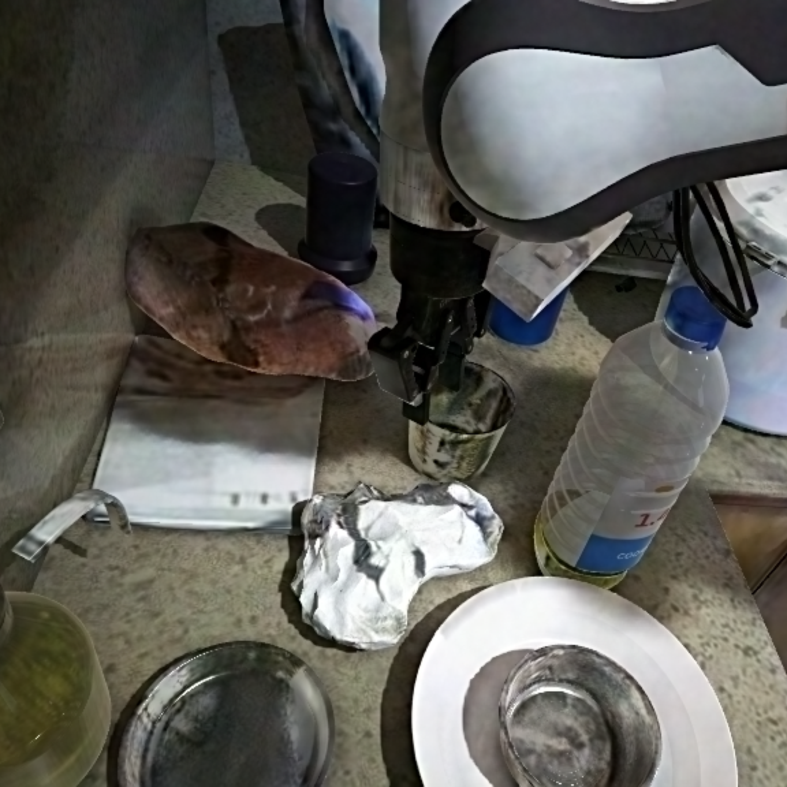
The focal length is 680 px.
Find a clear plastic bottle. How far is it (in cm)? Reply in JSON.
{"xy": [625, 472], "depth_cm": 49.1}
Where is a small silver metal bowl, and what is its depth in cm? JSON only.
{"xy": [570, 712], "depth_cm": 51.4}
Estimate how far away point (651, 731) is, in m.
0.477
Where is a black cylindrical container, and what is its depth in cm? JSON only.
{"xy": [350, 250], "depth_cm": 85.3}
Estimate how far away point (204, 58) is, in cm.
93.9
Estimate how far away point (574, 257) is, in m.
0.406
